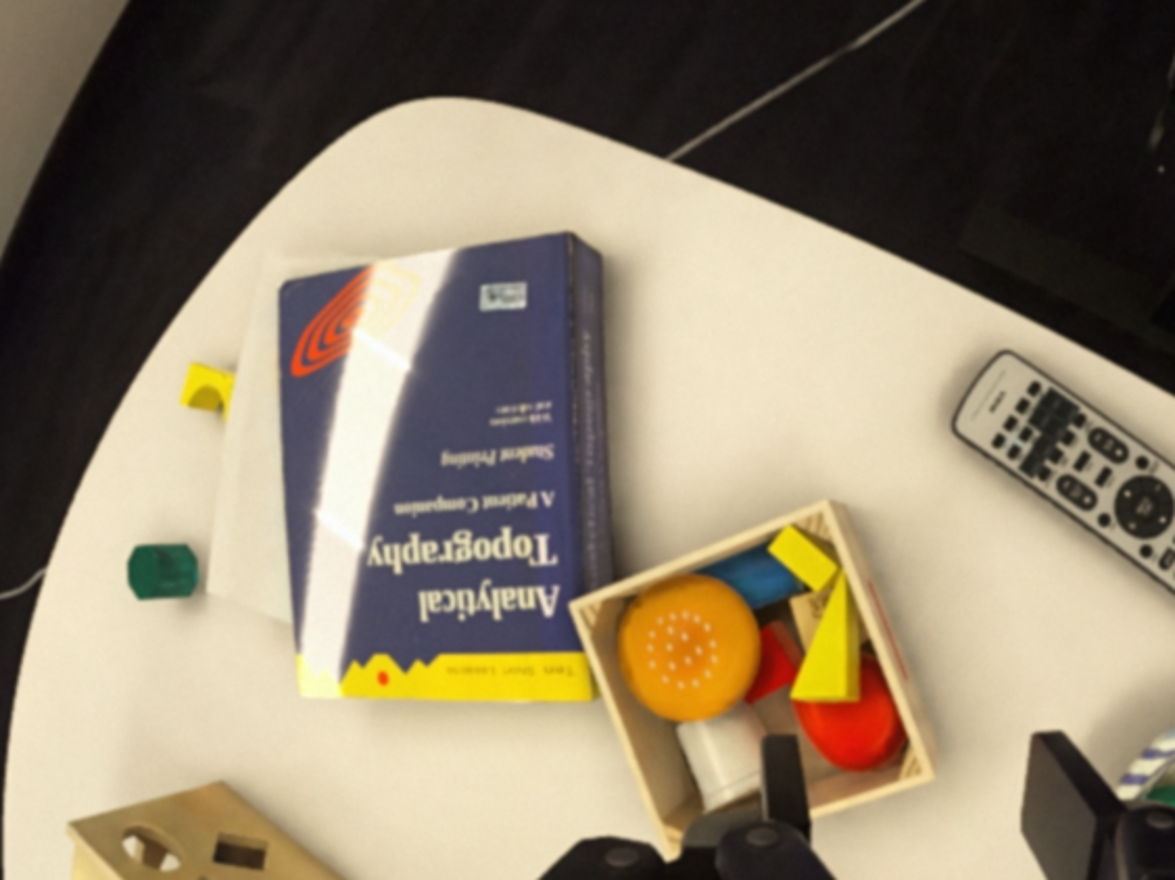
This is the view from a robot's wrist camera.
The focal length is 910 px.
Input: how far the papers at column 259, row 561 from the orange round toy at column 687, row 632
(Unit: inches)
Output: 10.5 in.
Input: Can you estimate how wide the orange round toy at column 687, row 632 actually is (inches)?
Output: 2.7 in.
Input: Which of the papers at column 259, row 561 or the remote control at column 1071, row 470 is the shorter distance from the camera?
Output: The remote control.
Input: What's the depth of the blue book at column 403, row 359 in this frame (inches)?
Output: 18.2 in.
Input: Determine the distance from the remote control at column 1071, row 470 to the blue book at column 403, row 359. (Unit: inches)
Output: 13.5 in.
